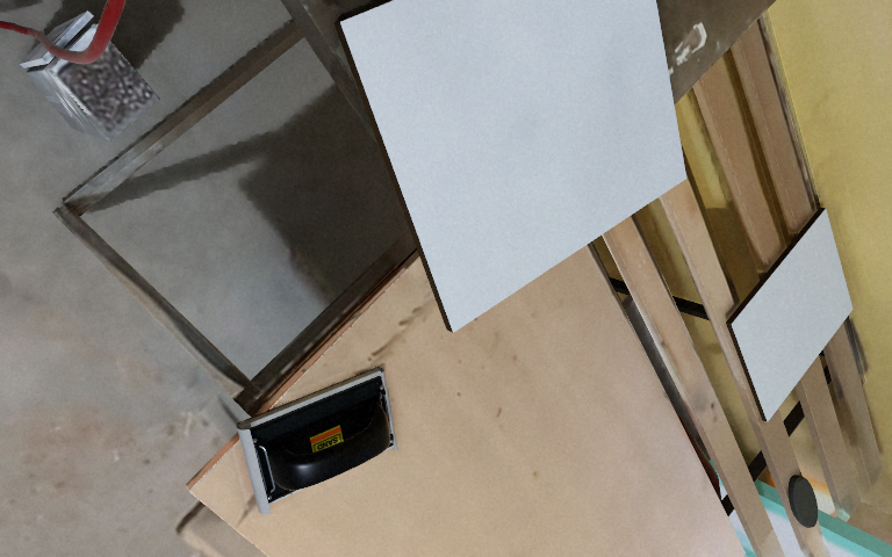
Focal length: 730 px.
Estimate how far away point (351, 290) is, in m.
0.85
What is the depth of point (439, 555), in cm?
97.3
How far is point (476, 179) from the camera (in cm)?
57.0
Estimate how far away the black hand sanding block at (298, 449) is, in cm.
81.5
